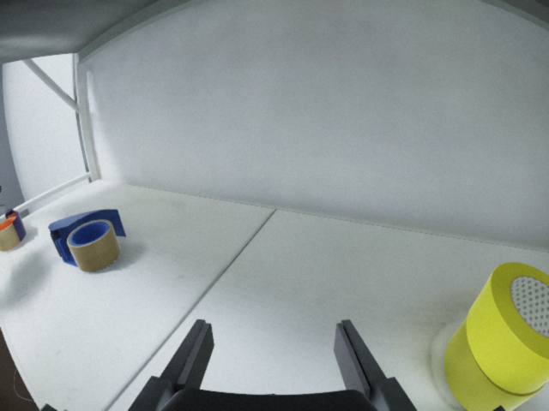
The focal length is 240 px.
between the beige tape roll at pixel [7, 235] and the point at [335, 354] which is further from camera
The beige tape roll at pixel [7, 235].
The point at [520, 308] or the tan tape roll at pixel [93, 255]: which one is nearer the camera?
The point at [520, 308].
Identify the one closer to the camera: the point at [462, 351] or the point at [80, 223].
The point at [462, 351].
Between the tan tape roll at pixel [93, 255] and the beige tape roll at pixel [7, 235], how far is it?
334 mm.
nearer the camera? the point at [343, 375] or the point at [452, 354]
The point at [343, 375].
